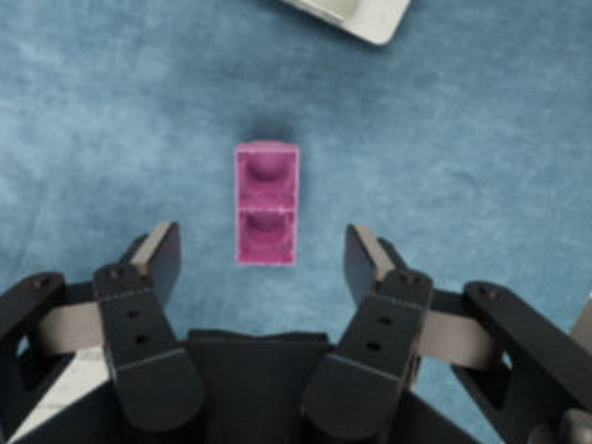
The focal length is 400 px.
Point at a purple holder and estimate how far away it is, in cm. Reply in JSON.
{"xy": [254, 228], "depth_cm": 24.5}
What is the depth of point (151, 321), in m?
0.08
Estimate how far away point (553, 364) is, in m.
0.08
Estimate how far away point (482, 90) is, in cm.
21.8
